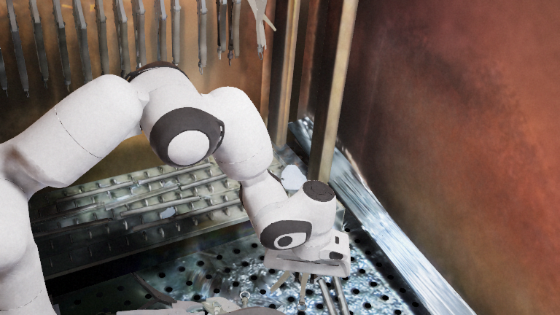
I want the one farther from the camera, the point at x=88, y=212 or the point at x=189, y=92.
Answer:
The point at x=88, y=212.
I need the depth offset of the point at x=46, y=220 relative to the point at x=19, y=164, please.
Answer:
1.9 feet.
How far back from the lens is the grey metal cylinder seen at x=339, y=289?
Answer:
5.0 feet.
